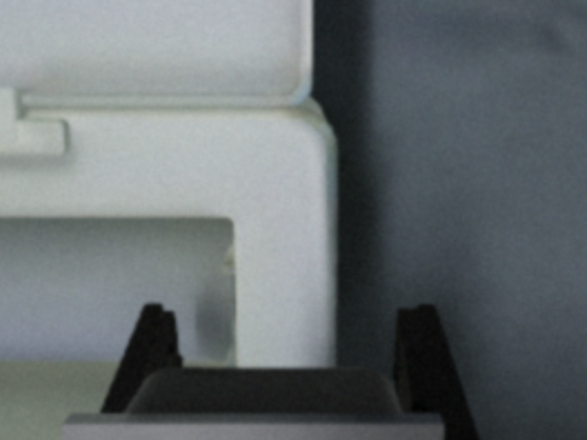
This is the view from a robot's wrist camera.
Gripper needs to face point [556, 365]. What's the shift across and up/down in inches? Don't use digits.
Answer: three inches right / two inches down
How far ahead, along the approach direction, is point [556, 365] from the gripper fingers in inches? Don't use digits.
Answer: two inches
